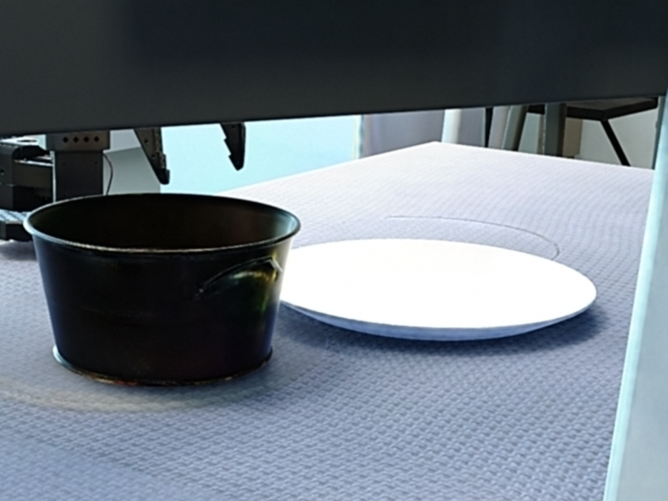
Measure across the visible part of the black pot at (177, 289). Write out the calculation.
Physical size ≈ 14.4 cm
Edges: (43, 289), (282, 289)
Size in the image = 282 - 43 = 239 px
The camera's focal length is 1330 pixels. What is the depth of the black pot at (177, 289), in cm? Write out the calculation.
Distance from the camera = focal length * physical size / size in the image = 1330 * 14.4 / 239 = 80.1 cm
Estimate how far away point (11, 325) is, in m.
0.900
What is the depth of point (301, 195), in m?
1.359
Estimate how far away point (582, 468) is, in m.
0.687
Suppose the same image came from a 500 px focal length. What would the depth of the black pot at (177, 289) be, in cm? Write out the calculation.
Distance from the camera = focal length * physical size / size in the image = 500 * 14.4 / 239 = 30.1 cm
